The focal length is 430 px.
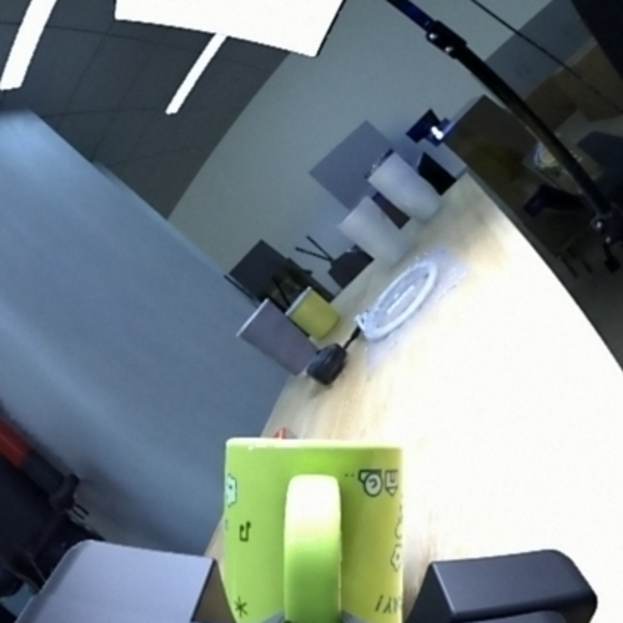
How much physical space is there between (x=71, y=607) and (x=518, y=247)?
0.435 metres

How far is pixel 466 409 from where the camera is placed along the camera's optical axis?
0.275 meters

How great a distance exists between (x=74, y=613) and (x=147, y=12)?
1.708 ft

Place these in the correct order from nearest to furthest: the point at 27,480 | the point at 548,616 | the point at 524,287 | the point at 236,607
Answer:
1. the point at 548,616
2. the point at 236,607
3. the point at 524,287
4. the point at 27,480

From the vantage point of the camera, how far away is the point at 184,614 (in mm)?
35

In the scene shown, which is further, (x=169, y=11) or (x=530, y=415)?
(x=169, y=11)

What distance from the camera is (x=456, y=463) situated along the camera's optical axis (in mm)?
241

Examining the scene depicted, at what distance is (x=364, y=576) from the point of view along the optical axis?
145 mm

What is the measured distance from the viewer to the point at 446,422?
285 mm

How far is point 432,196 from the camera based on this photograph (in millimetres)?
847

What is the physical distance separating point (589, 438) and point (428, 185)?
29.98 inches

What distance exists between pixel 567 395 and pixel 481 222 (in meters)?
0.396

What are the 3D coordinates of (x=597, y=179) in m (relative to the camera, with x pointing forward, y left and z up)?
(0.920, -0.728, 0.358)

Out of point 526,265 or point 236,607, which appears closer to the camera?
point 236,607

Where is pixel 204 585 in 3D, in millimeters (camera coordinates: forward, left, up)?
(40, 12, -29)

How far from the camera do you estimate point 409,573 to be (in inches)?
7.84

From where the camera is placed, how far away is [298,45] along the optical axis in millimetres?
428
